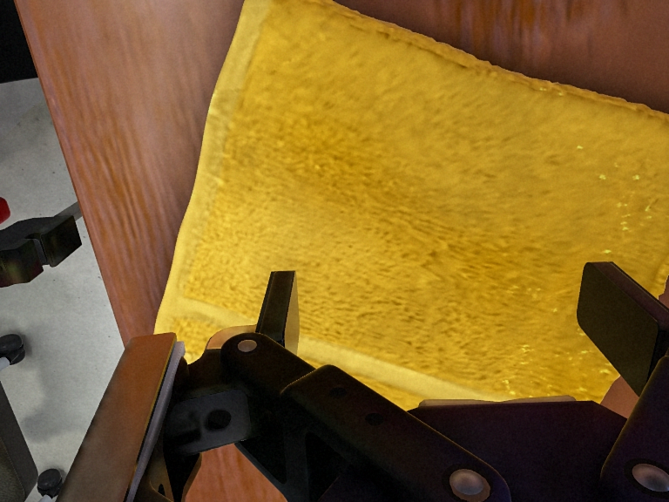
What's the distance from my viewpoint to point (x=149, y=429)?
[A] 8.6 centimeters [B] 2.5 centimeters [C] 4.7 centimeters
[A]
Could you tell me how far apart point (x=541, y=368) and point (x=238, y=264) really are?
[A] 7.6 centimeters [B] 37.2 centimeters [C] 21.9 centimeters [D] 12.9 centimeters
[D]
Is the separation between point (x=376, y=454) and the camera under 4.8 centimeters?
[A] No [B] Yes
[A]
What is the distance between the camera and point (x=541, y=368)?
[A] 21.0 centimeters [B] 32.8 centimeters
[A]
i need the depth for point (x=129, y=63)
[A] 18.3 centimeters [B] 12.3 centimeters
[A]
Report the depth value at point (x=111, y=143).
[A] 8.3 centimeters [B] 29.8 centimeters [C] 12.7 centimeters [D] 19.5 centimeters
[D]
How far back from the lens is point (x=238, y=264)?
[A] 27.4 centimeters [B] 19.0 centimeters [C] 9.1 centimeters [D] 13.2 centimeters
[B]
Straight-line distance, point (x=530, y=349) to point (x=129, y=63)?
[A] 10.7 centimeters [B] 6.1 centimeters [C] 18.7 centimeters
[C]
